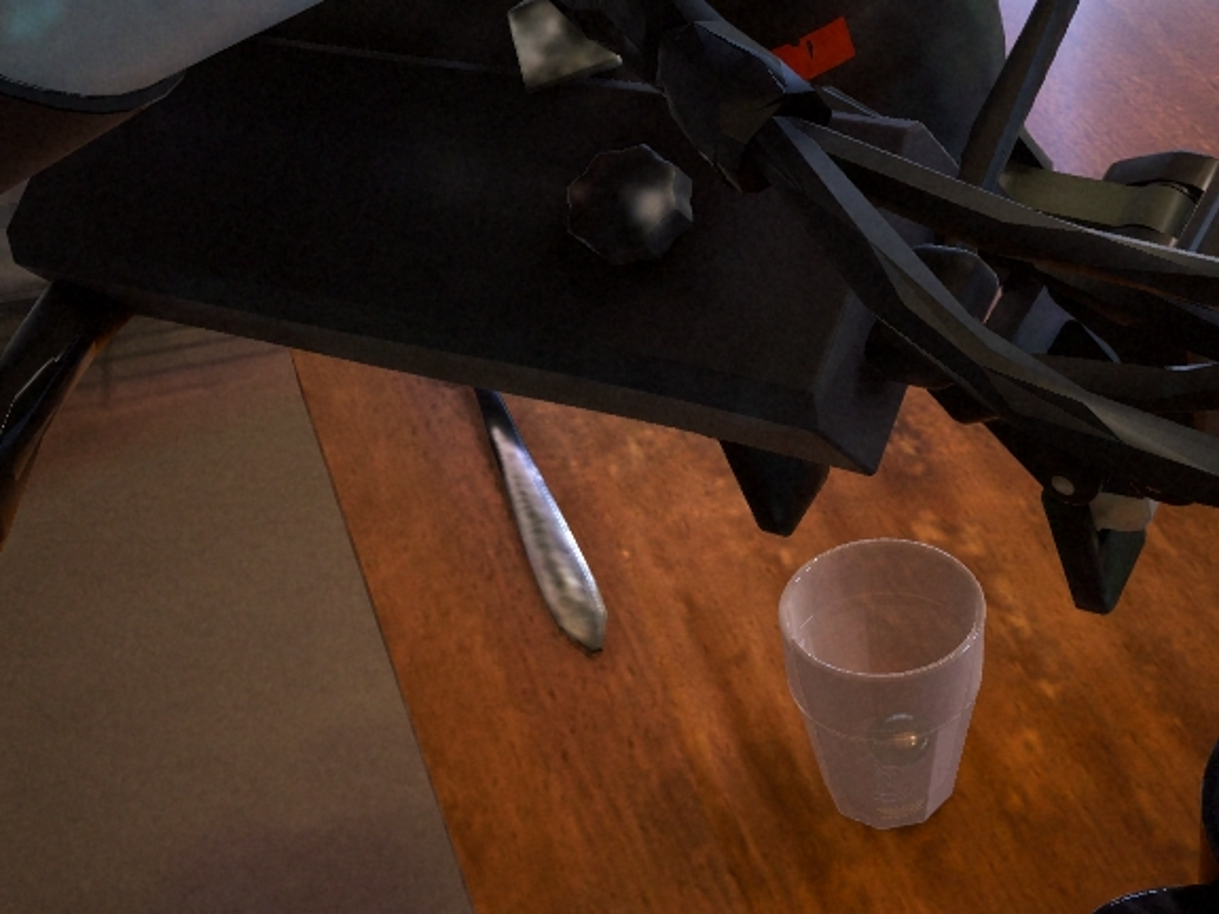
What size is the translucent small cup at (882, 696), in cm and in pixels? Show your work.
Actual span ≈ 7.4 cm
Edges: (882, 540), (882, 828)
Span in pixels = 828 - 540 = 288 px
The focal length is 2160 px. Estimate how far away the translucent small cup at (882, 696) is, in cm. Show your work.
Depth = focal length * actual span / span in pixels = 2160 * 7.4 / 288 = 55.5 cm
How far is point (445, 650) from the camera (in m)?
0.62
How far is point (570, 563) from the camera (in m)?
0.64
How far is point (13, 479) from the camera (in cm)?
28.8
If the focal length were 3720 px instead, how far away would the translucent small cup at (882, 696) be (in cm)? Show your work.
Depth = focal length * actual span / span in pixels = 3720 * 7.4 / 288 = 95.6 cm
